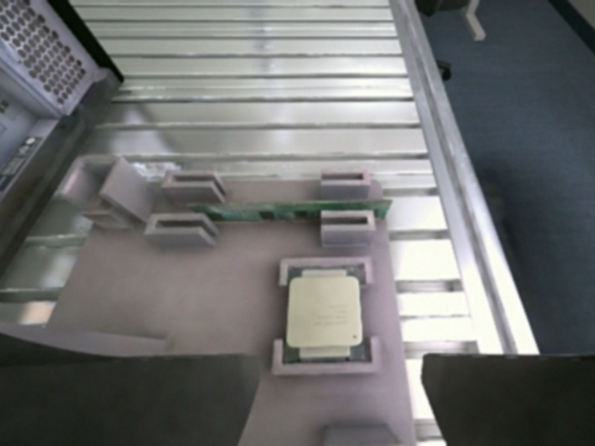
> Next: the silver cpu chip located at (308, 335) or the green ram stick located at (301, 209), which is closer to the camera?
silver cpu chip
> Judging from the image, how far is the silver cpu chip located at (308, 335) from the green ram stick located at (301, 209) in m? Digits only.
0.079
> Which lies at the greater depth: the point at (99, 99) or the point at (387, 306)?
point at (99, 99)
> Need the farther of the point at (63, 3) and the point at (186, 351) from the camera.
point at (63, 3)
